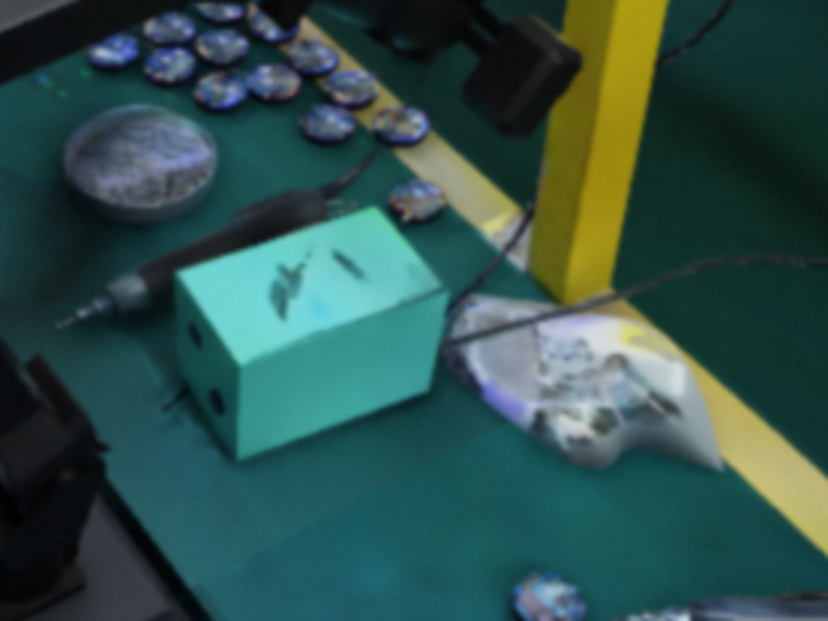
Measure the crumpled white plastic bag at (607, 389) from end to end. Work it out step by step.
Actual span ≈ 15.7 cm
Edges: (471, 387), (701, 392)
Span in pixels = sqrt((701 - 471)^2 + (392 - 387)^2) = 230 px
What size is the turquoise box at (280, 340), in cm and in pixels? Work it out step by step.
Actual span ≈ 19.6 cm
Edges: (180, 374), (443, 287)
Span in pixels = sqrt((443 - 180)^2 + (374 - 287)^2) = 277 px
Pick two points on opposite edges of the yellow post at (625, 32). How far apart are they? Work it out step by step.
Actual span ≈ 6.3 cm
Edges: (564, 20), (659, 39)
Span in pixels = sqrt((659 - 564)^2 + (39 - 20)^2) = 97 px
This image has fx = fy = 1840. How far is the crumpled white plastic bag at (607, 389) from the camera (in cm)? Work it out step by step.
Distance from the camera = focal length * actual span / span in pixels = 1840 * 15.7 / 230 = 125.6 cm
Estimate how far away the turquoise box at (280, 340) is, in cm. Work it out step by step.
Distance from the camera = focal length * actual span / span in pixels = 1840 * 19.6 / 277 = 130.2 cm
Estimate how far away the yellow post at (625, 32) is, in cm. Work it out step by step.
Distance from the camera = focal length * actual span / span in pixels = 1840 * 6.3 / 97 = 119.5 cm
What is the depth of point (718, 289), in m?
1.383
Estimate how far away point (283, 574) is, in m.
1.175
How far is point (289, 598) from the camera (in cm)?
116.2
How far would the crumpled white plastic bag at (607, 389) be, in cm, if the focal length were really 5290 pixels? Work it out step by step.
Distance from the camera = focal length * actual span / span in pixels = 5290 * 15.7 / 230 = 361.1 cm
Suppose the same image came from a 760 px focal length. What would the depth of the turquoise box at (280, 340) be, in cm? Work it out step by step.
Distance from the camera = focal length * actual span / span in pixels = 760 * 19.6 / 277 = 53.8 cm
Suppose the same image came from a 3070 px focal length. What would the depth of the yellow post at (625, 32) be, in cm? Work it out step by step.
Distance from the camera = focal length * actual span / span in pixels = 3070 * 6.3 / 97 = 199.4 cm
